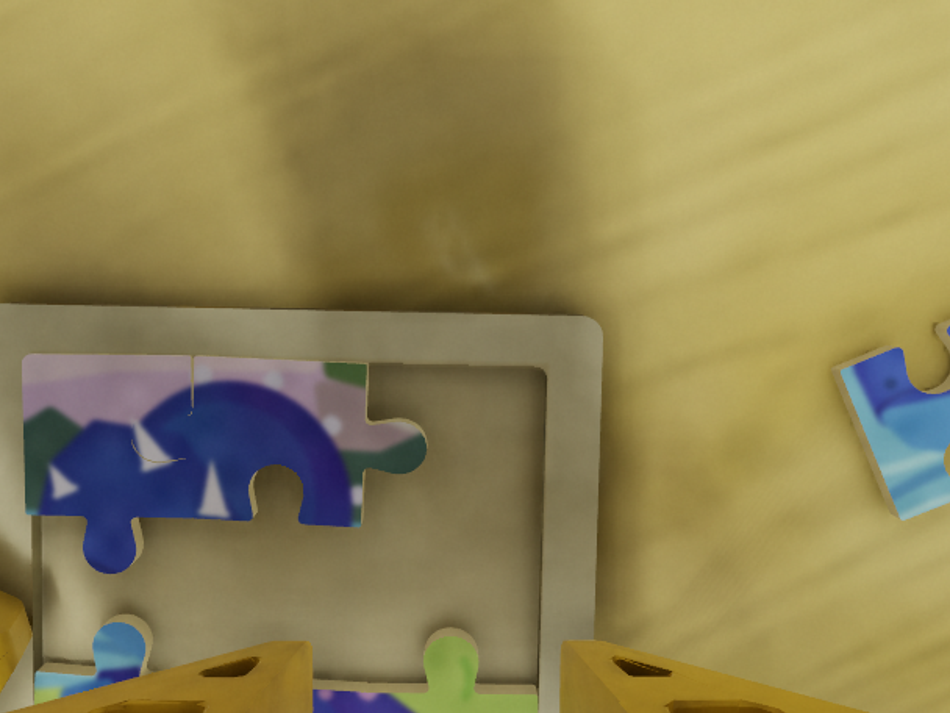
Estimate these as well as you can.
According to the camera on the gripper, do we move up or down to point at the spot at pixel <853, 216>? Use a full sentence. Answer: To face the spot at pixel <853, 216> head-on, the arm should shift in its camera frame up.
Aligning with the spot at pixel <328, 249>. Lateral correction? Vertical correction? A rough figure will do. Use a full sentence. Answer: To line the gripper up with the spot at pixel <328, 249>, it should move 2 cm left and 6 cm up.
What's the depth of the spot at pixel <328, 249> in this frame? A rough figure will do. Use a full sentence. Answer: The spot at pixel <328, 249> lies at roughly 9 cm from the camera.
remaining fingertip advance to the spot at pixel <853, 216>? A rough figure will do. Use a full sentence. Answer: Counting only the direction the gripper points, the spot at pixel <853, 216> is ahead of the jaw tips by 2 cm.
